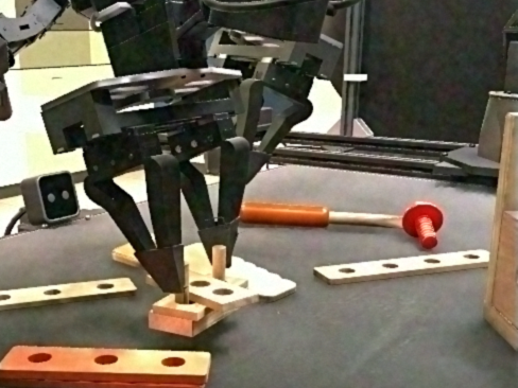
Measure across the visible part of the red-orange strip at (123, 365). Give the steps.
True size ≈ 11.0 cm
Opposite edges: (1, 362), (208, 368)
Size in pixels = √((208 - 1)² + (368 - 362)²) = 207 px
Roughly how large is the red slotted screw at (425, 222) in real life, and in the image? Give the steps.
True size ≈ 3.3 cm
Opposite edges: (413, 236), (438, 208)
Size in pixels = √((438 - 413)² + (236 - 208)²) = 38 px
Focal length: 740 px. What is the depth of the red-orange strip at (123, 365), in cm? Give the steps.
Depth = focal length × true size / size in pixels = 740 × 11.0 / 207 = 39.3 cm
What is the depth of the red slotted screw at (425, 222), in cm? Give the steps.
Depth = focal length × true size / size in pixels = 740 × 3.3 / 38 = 64.3 cm
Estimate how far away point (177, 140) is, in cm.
46.4
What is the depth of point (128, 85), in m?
0.378
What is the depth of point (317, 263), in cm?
58.6
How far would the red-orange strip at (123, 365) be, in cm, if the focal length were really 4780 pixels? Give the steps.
Depth = focal length × true size / size in pixels = 4780 × 11.0 / 207 = 254.0 cm
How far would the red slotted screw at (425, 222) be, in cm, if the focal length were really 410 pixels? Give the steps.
Depth = focal length × true size / size in pixels = 410 × 3.3 / 38 = 35.6 cm
